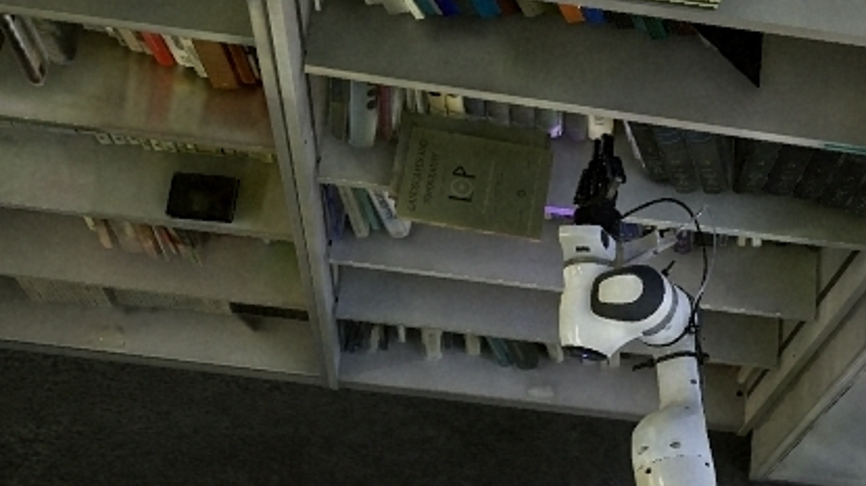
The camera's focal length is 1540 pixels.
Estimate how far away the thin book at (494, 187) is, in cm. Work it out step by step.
Actual size ≈ 23.5 cm
Endpoints: (405, 172), (546, 196)
Size in pixels = sqrt((546 - 405)^2 + (196 - 172)^2) = 143 px
Distance from the camera = focal length * actual size / size in pixels = 1540 * 23.5 / 143 = 253.1 cm
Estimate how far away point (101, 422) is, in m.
3.534
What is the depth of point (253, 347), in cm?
356.9
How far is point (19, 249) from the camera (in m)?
3.189
